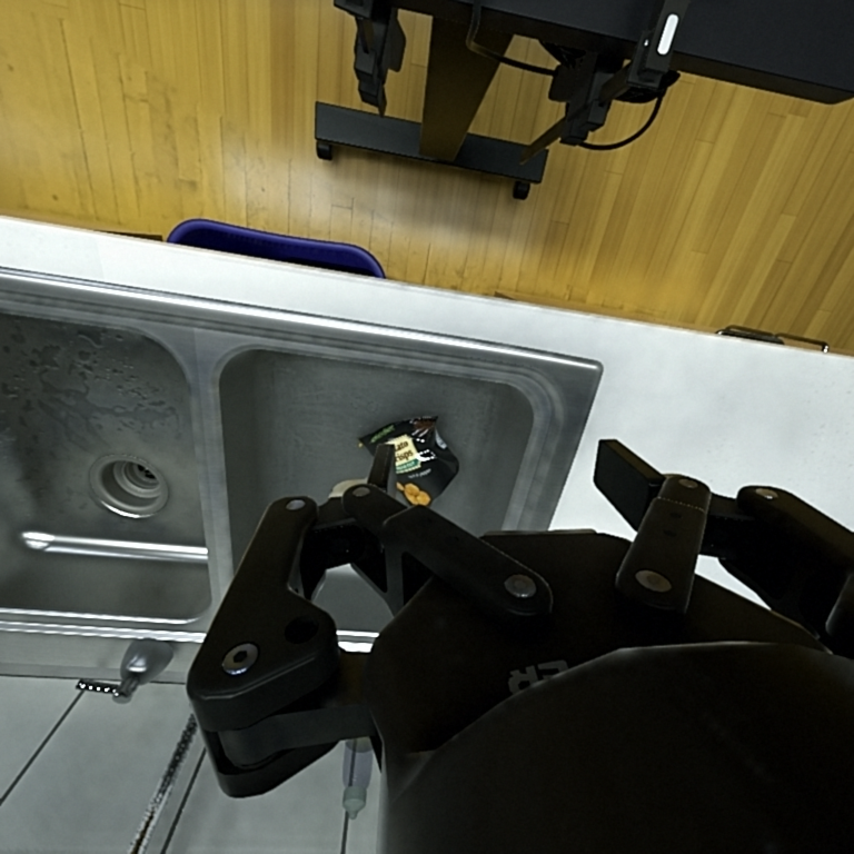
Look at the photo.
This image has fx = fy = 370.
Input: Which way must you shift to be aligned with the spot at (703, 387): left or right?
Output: Right
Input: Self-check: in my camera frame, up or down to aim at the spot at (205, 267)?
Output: Up
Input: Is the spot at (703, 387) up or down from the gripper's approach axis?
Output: Down
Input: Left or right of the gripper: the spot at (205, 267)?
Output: Left
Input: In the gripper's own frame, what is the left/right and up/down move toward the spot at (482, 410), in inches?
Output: Right 2.3 inches, down 3.9 inches
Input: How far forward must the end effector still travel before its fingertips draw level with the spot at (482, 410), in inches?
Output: Around 14.1 inches
